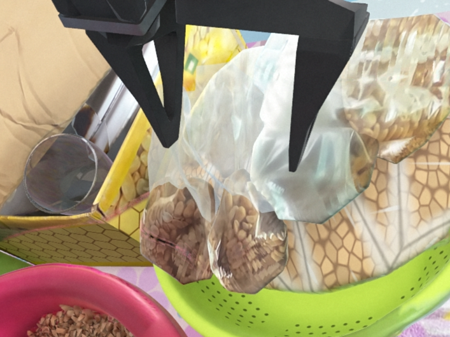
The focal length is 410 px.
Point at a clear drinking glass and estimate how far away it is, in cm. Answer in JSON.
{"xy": [61, 161], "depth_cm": 46.7}
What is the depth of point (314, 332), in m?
0.376
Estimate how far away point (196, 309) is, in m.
0.357
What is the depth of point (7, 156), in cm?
42.2
